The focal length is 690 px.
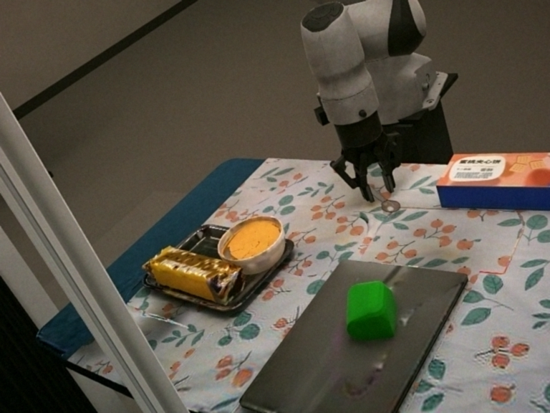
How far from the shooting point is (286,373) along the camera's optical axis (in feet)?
3.083

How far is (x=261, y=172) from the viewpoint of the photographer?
4.871 feet

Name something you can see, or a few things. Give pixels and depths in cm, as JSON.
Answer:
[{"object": "yellow biscuit package", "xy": [205, 275], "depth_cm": 111.7}, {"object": "bowl", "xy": [269, 261], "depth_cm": 113.7}, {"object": "green toy block", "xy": [369, 302], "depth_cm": 91.9}, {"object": "spoon", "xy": [388, 203], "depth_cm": 121.4}]

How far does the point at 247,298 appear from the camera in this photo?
3.708 feet

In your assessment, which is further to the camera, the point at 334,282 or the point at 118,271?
the point at 118,271

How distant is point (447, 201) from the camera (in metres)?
1.138

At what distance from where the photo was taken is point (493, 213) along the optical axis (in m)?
1.095

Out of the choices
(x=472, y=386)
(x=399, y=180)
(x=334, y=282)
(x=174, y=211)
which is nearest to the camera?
(x=472, y=386)

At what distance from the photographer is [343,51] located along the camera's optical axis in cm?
104.8

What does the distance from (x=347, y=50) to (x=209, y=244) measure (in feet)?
1.534

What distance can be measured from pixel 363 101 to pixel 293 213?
293 millimetres

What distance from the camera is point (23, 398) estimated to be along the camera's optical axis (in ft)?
4.542

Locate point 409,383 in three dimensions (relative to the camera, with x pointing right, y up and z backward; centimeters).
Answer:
(16.7, -22.0, -85.3)

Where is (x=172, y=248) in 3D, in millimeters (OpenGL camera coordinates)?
(-183, -75, -1234)

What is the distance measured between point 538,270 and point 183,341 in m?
0.545

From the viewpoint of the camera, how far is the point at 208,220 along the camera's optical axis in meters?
1.391

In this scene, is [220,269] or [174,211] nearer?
[220,269]

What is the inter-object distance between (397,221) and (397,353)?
1.044 ft
